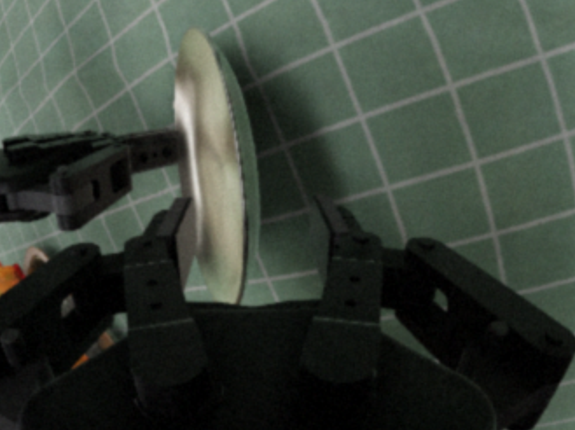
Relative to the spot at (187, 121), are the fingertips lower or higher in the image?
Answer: lower
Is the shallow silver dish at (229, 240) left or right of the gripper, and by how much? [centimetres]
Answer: left: 1.2 centimetres
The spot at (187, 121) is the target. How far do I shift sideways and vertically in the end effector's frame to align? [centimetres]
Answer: left: 4.0 centimetres; up: 2.3 centimetres
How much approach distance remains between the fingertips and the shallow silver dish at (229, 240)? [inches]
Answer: 1.9 inches
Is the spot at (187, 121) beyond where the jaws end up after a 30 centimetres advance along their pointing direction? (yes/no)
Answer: no
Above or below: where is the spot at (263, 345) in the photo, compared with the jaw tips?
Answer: below
